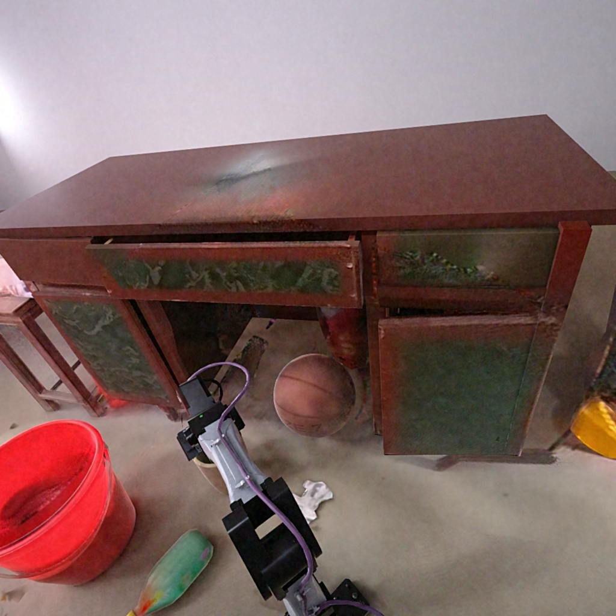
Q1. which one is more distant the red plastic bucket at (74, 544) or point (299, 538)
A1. The red plastic bucket at (74, 544).

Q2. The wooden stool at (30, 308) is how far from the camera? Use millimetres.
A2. 1037 mm.

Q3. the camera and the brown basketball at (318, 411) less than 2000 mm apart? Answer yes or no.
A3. Yes.

